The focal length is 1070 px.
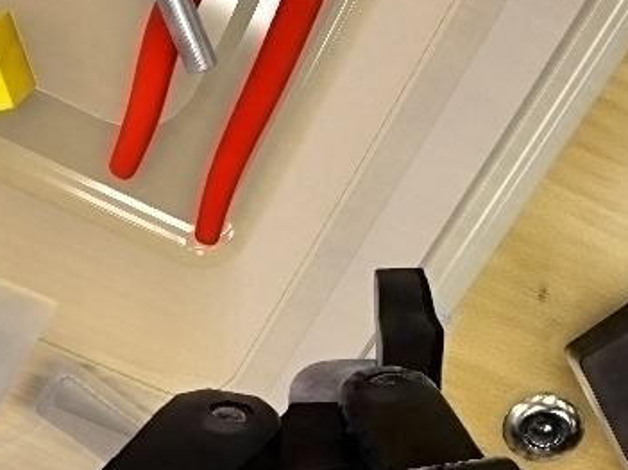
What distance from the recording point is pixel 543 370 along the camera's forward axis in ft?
1.305

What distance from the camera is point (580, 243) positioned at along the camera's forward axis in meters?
0.376

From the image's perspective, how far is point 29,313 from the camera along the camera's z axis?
1.057 feet

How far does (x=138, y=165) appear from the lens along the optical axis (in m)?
0.369

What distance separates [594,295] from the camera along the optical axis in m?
0.383

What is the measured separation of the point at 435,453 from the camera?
0.108m

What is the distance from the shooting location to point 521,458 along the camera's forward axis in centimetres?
41.5

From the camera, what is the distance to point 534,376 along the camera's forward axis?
0.399m
